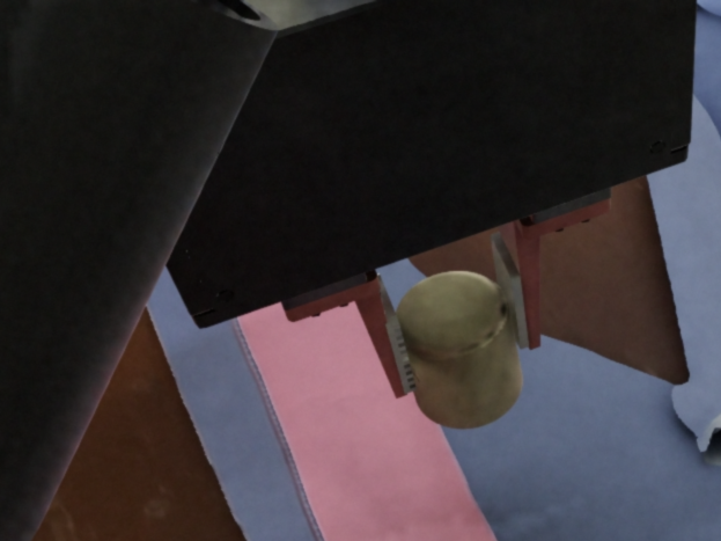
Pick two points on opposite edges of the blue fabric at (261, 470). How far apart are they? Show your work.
Actual size ≈ 2.8 cm
Edges: (221, 486), (292, 458)
Size in the image = √((292 - 221)² + (486 - 458)²) = 76 px
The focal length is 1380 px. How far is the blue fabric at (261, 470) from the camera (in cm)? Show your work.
Depth = focal length · actual size / size in the image = 1380 · 2.8 / 76 = 50.8 cm
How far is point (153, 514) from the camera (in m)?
0.502
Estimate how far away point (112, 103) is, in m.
0.182
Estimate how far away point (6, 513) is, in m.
0.205
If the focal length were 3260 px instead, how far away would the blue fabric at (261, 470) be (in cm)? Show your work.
Depth = focal length · actual size / size in the image = 3260 · 2.8 / 76 = 120.1 cm
